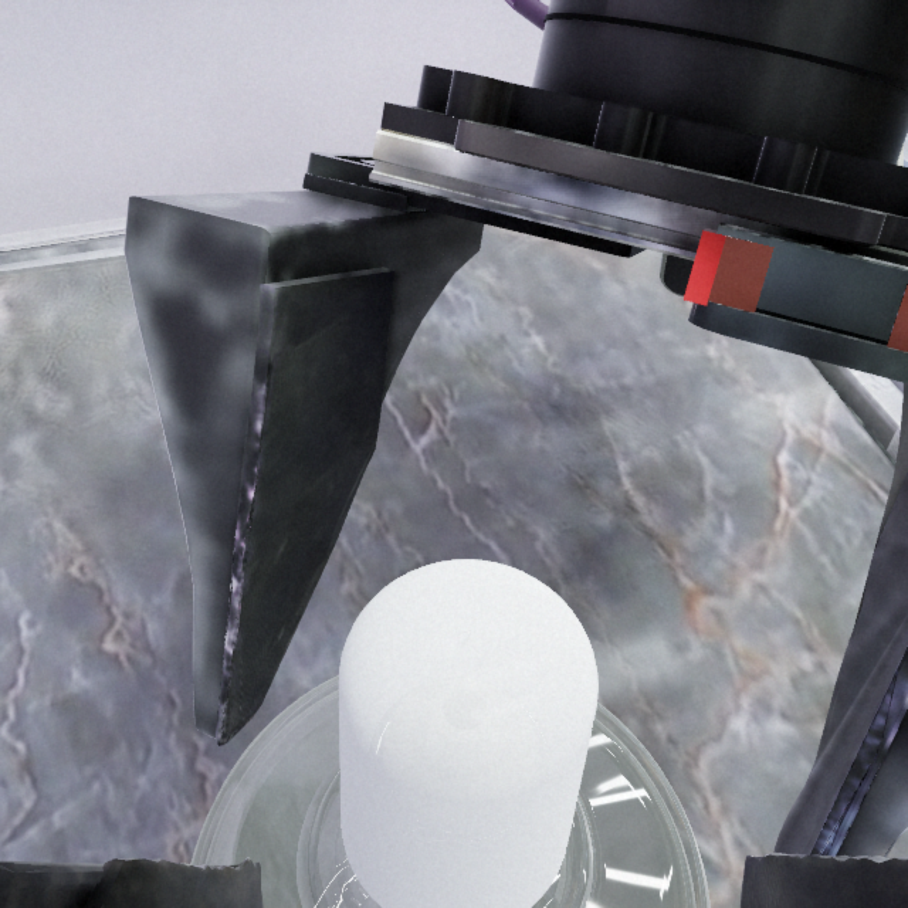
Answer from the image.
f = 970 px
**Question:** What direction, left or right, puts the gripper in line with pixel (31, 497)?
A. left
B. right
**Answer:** A

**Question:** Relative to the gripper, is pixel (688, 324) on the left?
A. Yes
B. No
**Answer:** B

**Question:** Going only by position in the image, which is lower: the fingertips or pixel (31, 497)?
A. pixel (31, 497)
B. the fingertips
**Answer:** B

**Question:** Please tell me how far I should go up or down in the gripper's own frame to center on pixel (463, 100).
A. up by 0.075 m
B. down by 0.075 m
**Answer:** A

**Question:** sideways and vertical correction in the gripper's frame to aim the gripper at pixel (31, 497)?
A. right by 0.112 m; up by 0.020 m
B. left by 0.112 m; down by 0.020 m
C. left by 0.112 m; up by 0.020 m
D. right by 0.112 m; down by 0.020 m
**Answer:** B

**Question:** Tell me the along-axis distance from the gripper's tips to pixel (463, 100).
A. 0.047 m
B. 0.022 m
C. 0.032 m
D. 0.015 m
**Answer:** A

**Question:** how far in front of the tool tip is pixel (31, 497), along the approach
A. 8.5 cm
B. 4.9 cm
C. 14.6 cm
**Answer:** C

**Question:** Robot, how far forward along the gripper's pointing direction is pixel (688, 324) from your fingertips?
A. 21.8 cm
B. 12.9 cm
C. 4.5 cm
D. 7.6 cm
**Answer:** A

